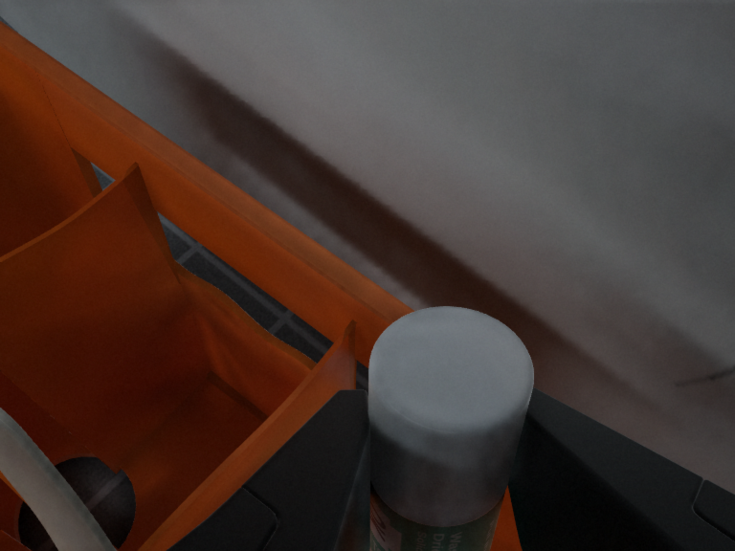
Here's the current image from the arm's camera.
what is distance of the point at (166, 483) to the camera Close to 24.8 cm.
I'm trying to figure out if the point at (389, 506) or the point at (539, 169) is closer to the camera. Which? The point at (389, 506) is closer to the camera.
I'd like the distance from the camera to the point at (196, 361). Estimated at 25.3 cm.
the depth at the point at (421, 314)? About 9.6 cm.
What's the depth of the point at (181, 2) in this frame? Roughly 21.0 cm from the viewpoint.
